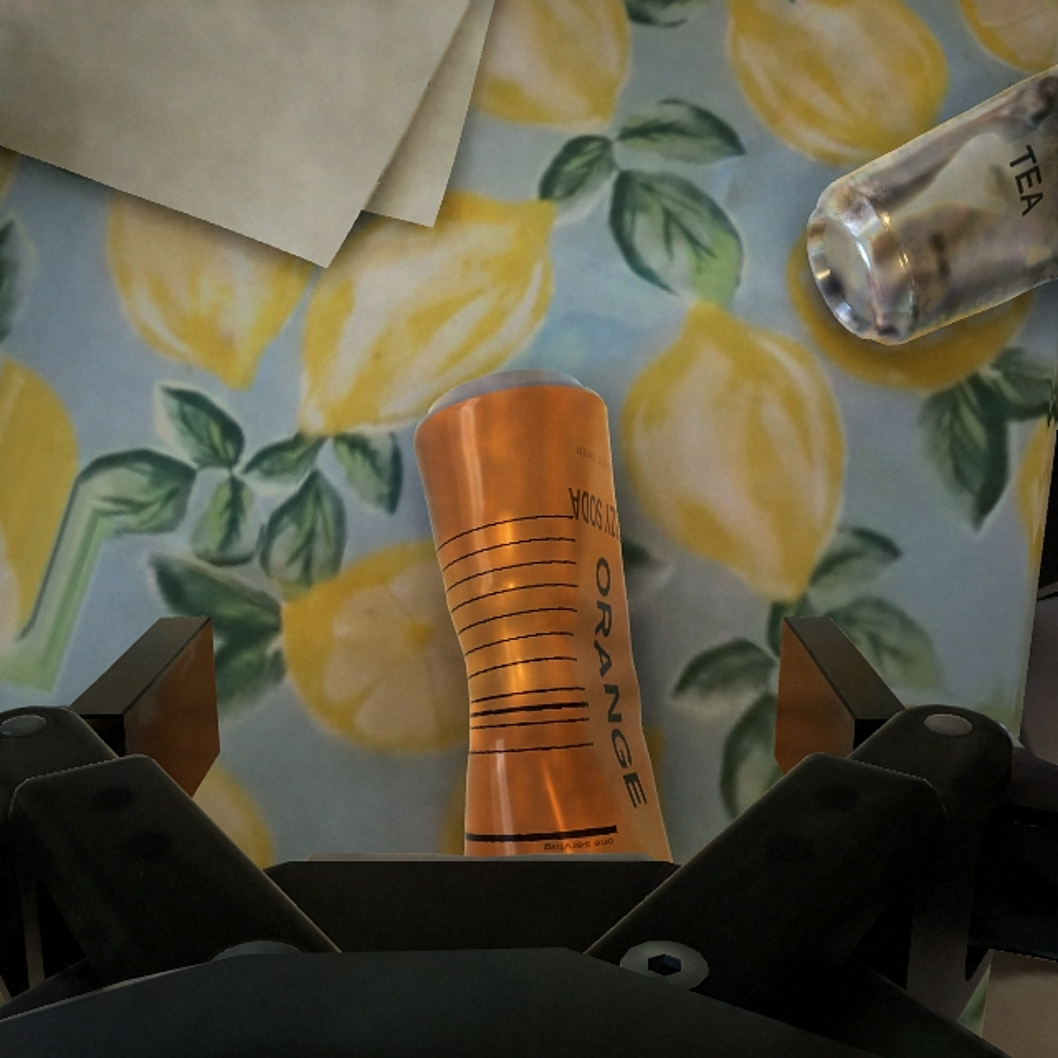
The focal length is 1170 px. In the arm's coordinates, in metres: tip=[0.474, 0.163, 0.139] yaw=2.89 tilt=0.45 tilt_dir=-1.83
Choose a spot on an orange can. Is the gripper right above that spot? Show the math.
Orange can: at (513, 440)
Going straight down, the gripper lands at: (510, 703)
Offset right in the image ≈ 0.000 m
Offset up in the image ≈ 0.070 m
Image right, in the arm's axes = (cos(yaw), sin(yaw)) = (cos(2.89), sin(2.89)) = (-0.969, 0.249)
Image up, in the arm's axes = (-sin(yaw), cos(yaw)) = (-0.249, -0.969)
Move = offset right · image right + offset up · image up = 0.000 · (-0.969, 0.249) + 0.070 · (-0.249, -0.969) = (-0.017, -0.068) m
Goal = tip + move = (0.474, 0.163) + (-0.017, -0.068) = (0.457, 0.095) m
Length of the move = √((-0.017)² + (-0.068)²) = 0.070 m
Lined up (within 0.02 m)? 0.070 ≥ 0.02, so no
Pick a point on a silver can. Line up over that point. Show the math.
Silver can: at (996, 209)
Going straight down, the gripper lands at: (510, 703)
Offset right in the image ≈ 0.138 m
Offset up in the image ≈ 0.143 m
Image right, in the arm's axes = (cos(yaw), sin(yaw)) = (cos(2.89), sin(2.89)) = (-0.969, 0.249)
Image up, in the arm's axes = (-sin(yaw), cos(yaw)) = (-0.249, -0.969)
Move = offset right · image right + offset up · image up = 0.138 · (-0.969, 0.249) + 0.143 · (-0.249, -0.969) = (-0.169, -0.104) m
Goal = tip + move = (0.474, 0.163) + (-0.169, -0.104) = (0.305, 0.059) m
Length of the move = √((-0.169)² + (-0.104)²) = 0.198 m
Lined up before the move (within 0.02 m)? 0.198 ≥ 0.02, so no
